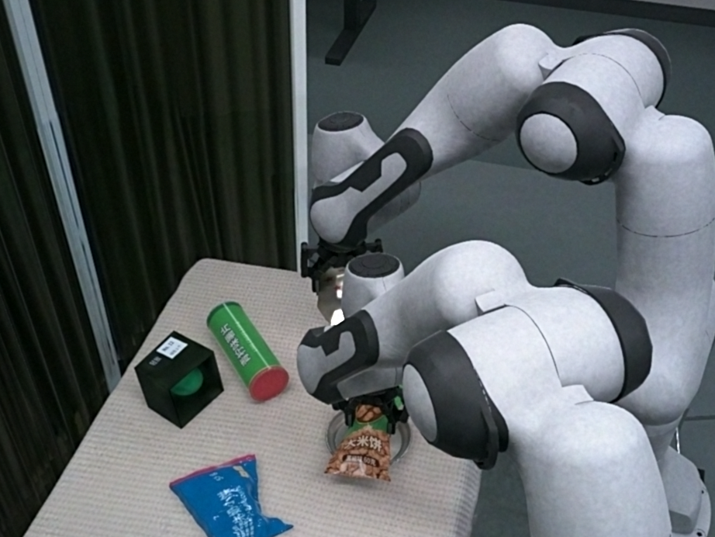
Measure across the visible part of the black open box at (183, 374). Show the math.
True size ≈ 14.8 cm
Edges: (148, 408), (210, 349)
Size in the image = √((210 − 148)² + (408 − 349)²) = 86 px
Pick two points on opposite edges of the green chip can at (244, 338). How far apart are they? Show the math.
True size ≈ 6.9 cm
Edges: (224, 353), (257, 330)
Size in the image = √((257 − 224)² + (353 − 330)²) = 40 px
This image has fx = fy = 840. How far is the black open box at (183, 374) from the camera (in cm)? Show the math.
Distance from the camera = focal length × true size ÷ size in the image = 840 × 14.8 ÷ 86 = 144.6 cm
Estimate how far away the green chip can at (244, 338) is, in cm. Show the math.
Distance from the camera = focal length × true size ÷ size in the image = 840 × 6.9 ÷ 40 = 144.9 cm
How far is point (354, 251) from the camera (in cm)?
139.5
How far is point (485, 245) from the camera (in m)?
0.760
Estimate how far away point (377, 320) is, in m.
0.877
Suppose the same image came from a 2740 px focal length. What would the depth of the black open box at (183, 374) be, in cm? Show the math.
Distance from the camera = focal length × true size ÷ size in the image = 2740 × 14.8 ÷ 86 = 471.5 cm
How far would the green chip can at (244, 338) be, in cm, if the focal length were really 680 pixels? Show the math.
Distance from the camera = focal length × true size ÷ size in the image = 680 × 6.9 ÷ 40 = 117.3 cm
